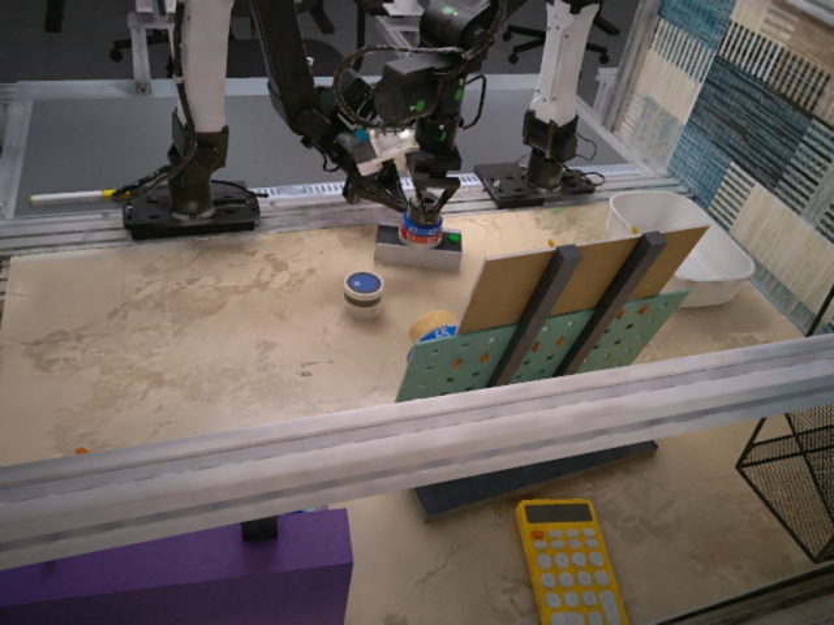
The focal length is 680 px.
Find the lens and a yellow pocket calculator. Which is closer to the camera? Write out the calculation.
Lens: at (366, 294), depth ≈ 90.5 cm
Yellow pocket calculator: at (570, 574), depth ≈ 67.1 cm
Compare the depths: 67.1 < 90.5
Answer: yellow pocket calculator
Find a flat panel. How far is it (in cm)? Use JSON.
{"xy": [482, 310], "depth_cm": 61.1}
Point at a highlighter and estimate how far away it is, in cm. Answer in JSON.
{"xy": [94, 195], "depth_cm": 106.5}
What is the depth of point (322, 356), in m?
0.874
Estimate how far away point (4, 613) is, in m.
0.427
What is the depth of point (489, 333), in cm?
64.5
